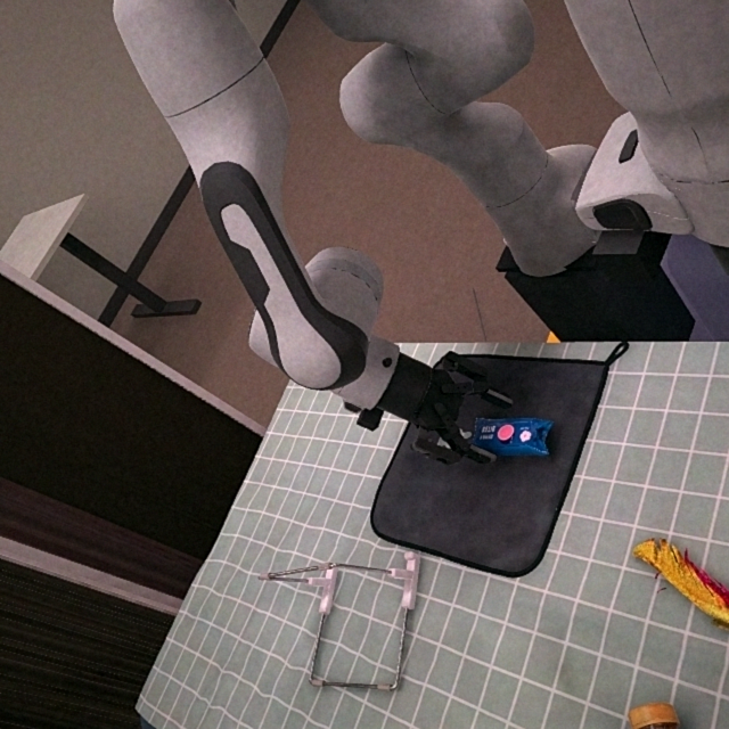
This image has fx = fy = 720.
* **foreground pick, the blue snack packet near (523, 440) vs the surface at (52, 509):** the blue snack packet near (523, 440)
* **nearest pick (the wire rack near (409, 601), the surface at (3, 292)):** the wire rack near (409, 601)
* **camera range to the surface at (136, 444):** 1.597 m
* **3D dist the wire rack near (409, 601) to the blue snack packet near (523, 440):** 0.245 m
* **viewer distance to the surface at (415, 243):** 2.625 m
* **distance from the surface at (566, 376) to the surface at (415, 243):** 1.762 m
* **nearest pick (the surface at (566, 376), the surface at (447, 350)):** the surface at (566, 376)
* **the surface at (630, 540) depth from viewpoint:** 0.764 m
